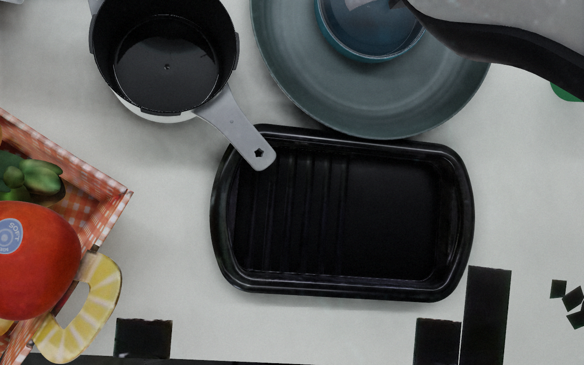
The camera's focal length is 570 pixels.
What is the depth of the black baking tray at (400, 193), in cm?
55.3
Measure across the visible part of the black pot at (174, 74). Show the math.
Physical size ≈ 9.7 cm
Edge pixels: (121, 102), (236, 65)
Size in pixels = sqrt((236 - 121)^2 + (102 - 65)^2) = 121 px
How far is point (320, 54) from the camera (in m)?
0.555
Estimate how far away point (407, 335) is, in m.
0.569
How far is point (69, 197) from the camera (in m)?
0.501
